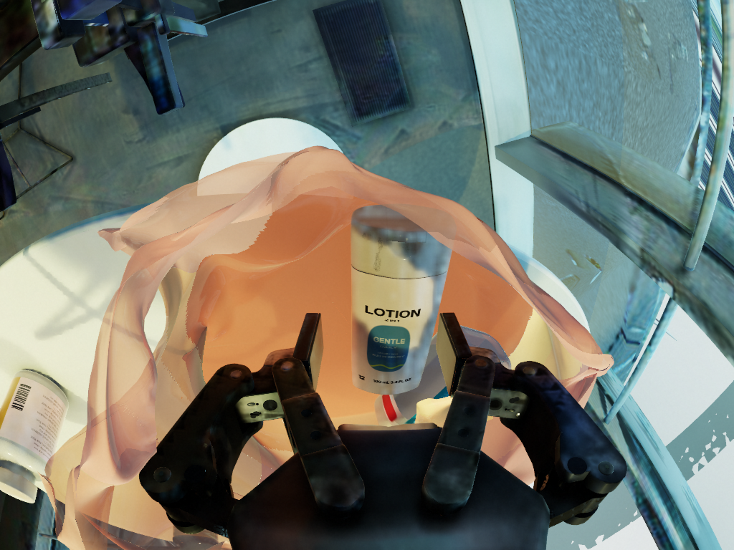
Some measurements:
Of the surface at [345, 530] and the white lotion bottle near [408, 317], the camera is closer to the surface at [345, 530].
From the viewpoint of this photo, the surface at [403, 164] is 126.2 centimeters away.
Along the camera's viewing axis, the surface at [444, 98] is 113.0 centimeters out.
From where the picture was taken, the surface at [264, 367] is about 12.6 centimeters away.
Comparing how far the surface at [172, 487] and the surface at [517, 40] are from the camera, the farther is the surface at [517, 40].
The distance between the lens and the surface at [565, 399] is 9.7 centimeters.
